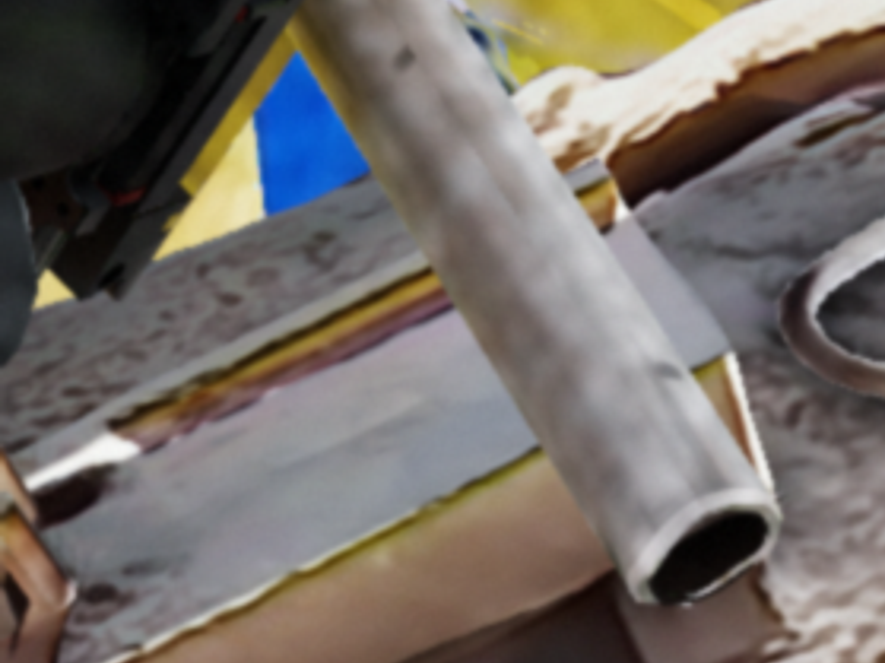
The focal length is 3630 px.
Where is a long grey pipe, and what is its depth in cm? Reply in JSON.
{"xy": [639, 467], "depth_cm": 57.7}
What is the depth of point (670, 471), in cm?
57.5
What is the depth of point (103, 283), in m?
0.620
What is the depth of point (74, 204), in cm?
58.0
